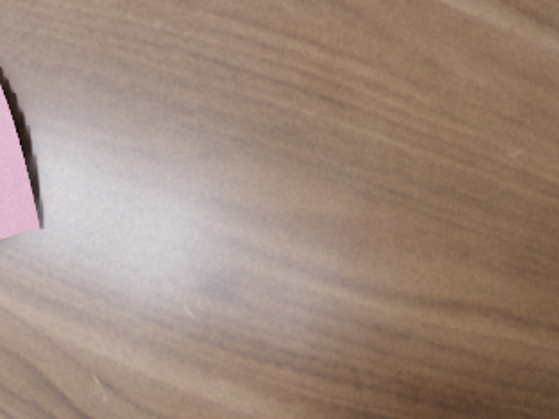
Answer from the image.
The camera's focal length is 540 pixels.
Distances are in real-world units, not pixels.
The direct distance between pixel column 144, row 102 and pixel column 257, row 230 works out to 6.5 centimetres.
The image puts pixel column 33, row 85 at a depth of 20.1 centimetres.
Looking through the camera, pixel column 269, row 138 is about 19.4 centimetres away.
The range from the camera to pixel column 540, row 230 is 18.7 centimetres.
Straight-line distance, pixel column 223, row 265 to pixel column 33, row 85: 10.8 centimetres.
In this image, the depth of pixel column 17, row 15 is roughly 20.0 centimetres.
